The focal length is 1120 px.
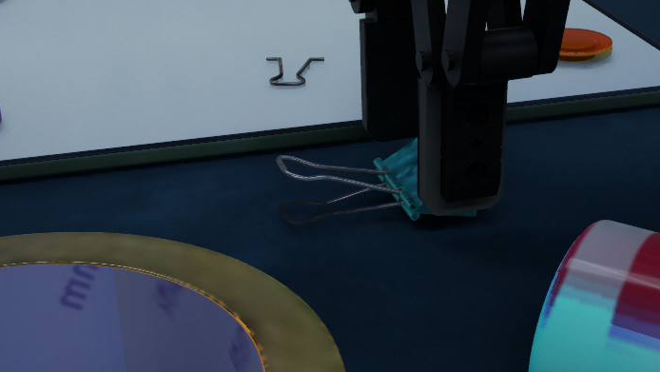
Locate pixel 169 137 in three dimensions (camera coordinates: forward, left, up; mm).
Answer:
(358, 51, 15)

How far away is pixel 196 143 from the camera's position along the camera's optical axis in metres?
0.354

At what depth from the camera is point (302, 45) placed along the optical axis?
17.20 inches

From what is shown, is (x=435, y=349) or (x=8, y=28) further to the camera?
(x=8, y=28)

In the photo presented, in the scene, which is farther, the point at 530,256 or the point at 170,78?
the point at 170,78

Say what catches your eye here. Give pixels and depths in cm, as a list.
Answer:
- teal binder clip (404,185): 31.9 cm

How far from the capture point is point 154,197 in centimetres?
33.3

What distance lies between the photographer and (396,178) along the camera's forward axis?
32.1 centimetres

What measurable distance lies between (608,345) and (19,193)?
20.2 cm

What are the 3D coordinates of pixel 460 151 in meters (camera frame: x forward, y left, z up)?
(0.281, -0.033, 0.009)

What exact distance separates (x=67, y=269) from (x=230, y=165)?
0.544 ft

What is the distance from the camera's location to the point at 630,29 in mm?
443

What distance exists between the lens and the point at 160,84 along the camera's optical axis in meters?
0.402

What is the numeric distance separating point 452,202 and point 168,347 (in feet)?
0.409

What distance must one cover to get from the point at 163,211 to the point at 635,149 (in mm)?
149

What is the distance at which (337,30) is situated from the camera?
1.483 ft

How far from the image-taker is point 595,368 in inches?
7.78

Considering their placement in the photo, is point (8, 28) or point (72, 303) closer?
point (72, 303)
